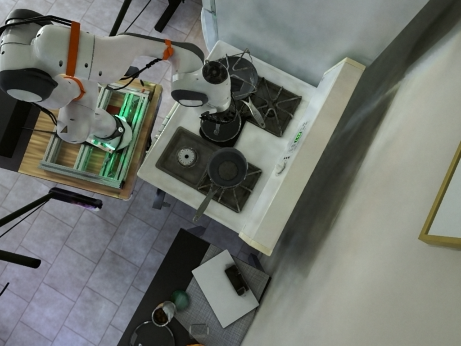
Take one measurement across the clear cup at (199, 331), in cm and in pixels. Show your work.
True size ~ 9.7 cm
Opposite edges: (188, 331), (209, 331)
Size in pixels = 209 - 188 = 21 px
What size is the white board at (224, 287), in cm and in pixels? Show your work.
True size ~ 29.8 cm
Opposite edges: (208, 260), (241, 316)
Size in pixels = sqrt((241 - 208)**2 + (316 - 260)**2) = 65 px
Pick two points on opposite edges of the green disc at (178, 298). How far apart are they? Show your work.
True size ~ 9.0 cm
Opposite edges: (174, 291), (185, 307)
Size in pixels = sqrt((185 - 174)**2 + (307 - 291)**2) = 19 px
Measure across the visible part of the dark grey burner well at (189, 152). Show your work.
True size ~ 22.1 cm
Opposite edges: (175, 178), (199, 136)
Size in pixels = sqrt((199 - 175)**2 + (178 - 136)**2) = 48 px
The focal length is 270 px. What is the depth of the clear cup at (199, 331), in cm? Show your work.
Distance from the camera = focal length * true size / size in pixels = 270 * 9.7 / 21 = 124.7 cm
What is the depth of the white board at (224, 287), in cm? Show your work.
Distance from the camera = focal length * true size / size in pixels = 270 * 29.8 / 65 = 123.8 cm
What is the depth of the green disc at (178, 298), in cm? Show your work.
Distance from the camera = focal length * true size / size in pixels = 270 * 9.0 / 19 = 127.9 cm
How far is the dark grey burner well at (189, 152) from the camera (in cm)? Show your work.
Distance from the camera = focal length * true size / size in pixels = 270 * 22.1 / 48 = 124.3 cm
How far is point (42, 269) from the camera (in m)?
2.03
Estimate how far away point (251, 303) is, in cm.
126.5
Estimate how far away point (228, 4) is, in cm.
109.2
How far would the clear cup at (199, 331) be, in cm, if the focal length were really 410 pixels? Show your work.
Distance from the camera = focal length * true size / size in pixels = 410 * 9.7 / 21 = 189.4 cm
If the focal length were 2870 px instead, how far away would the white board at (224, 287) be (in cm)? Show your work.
Distance from the camera = focal length * true size / size in pixels = 2870 * 29.8 / 65 = 1315.8 cm
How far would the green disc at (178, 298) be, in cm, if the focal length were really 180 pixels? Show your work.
Distance from the camera = focal length * true size / size in pixels = 180 * 9.0 / 19 = 85.3 cm
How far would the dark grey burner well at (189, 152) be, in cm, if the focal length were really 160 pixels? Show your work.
Distance from the camera = focal length * true size / size in pixels = 160 * 22.1 / 48 = 73.7 cm
